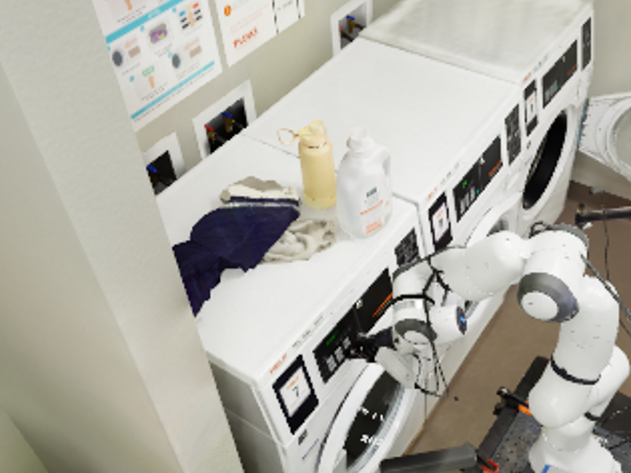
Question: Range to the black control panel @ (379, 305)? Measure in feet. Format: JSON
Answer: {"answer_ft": 6.5}

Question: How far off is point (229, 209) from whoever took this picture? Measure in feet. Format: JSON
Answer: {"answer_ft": 6.0}

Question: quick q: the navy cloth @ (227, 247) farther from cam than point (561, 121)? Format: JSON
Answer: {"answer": false}

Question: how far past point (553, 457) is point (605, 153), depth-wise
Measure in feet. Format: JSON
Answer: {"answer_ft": 4.8}

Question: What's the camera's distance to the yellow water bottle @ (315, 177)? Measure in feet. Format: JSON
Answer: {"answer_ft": 6.4}

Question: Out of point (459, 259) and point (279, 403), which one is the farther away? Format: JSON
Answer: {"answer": "point (279, 403)"}

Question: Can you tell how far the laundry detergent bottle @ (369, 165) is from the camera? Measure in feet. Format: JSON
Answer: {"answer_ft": 5.9}

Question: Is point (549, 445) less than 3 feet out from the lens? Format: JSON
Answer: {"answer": false}

